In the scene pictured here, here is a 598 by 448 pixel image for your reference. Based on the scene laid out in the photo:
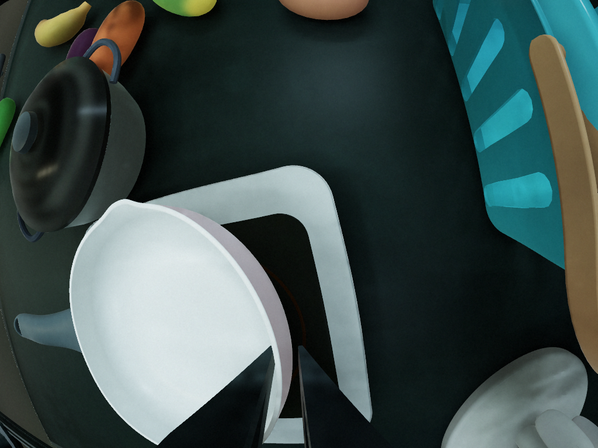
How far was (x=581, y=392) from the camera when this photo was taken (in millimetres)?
133

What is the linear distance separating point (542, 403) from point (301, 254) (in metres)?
0.215

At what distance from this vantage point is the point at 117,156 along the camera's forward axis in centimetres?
14.5

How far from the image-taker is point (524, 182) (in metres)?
0.151

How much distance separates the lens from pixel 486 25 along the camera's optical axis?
8.7cm

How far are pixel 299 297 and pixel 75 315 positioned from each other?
0.377ft

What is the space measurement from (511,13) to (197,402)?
214 millimetres

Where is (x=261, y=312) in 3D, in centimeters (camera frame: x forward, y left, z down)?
(8.3, 1.1, 2.6)

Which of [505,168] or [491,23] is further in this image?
[505,168]

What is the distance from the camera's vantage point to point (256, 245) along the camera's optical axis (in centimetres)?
14.1

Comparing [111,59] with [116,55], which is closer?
[116,55]

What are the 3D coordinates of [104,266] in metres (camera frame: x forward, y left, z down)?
(0.126, 0.098, 0.022)

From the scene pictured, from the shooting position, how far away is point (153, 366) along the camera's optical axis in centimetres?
13.2

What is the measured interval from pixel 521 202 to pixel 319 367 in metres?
0.164

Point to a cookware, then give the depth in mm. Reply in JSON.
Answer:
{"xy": [70, 106], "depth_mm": 122}

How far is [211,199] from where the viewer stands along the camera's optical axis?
0.144m

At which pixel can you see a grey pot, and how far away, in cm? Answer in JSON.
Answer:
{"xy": [115, 175], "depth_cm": 15.1}

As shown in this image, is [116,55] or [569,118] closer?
[569,118]

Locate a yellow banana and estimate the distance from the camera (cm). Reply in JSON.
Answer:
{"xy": [56, 27], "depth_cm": 17.3}

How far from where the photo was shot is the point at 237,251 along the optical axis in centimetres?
9.1
